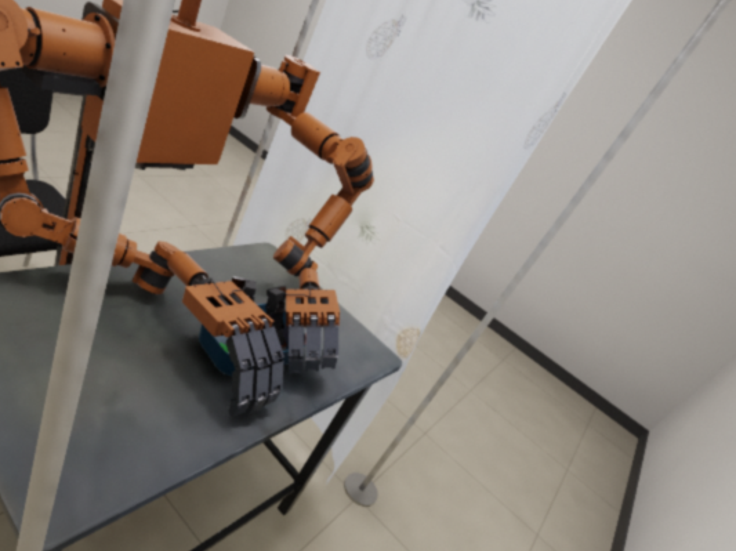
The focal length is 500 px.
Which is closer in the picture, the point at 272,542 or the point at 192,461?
the point at 192,461

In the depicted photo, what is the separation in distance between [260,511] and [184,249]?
169.5 cm

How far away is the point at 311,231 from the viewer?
1.325 metres

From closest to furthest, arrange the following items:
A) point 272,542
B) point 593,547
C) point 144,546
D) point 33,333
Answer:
1. point 33,333
2. point 144,546
3. point 272,542
4. point 593,547

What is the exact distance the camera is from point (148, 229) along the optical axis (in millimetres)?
2720

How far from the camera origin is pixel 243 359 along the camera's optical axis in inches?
35.29

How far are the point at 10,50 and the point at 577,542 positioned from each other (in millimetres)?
2614

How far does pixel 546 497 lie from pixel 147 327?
211.4 centimetres

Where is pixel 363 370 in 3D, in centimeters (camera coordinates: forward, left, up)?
(128.5, 1.7, -24.5)

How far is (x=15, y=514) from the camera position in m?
0.626

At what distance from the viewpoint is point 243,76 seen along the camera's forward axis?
1.195 m

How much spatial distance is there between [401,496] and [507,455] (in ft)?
2.586

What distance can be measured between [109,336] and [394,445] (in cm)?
113.9

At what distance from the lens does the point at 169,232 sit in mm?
2797

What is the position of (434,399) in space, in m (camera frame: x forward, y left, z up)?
(2.663, -0.328, -0.651)

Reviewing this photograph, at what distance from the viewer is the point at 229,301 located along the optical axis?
1012 mm

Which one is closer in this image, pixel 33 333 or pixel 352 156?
pixel 33 333

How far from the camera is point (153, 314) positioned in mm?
1084

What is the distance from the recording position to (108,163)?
0.821ft

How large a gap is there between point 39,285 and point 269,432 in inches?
22.82

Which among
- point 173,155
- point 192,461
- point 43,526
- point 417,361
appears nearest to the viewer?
point 43,526

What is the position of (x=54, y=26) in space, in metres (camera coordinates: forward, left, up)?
(0.851, 0.562, 0.444)

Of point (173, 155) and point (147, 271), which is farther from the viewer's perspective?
point (173, 155)
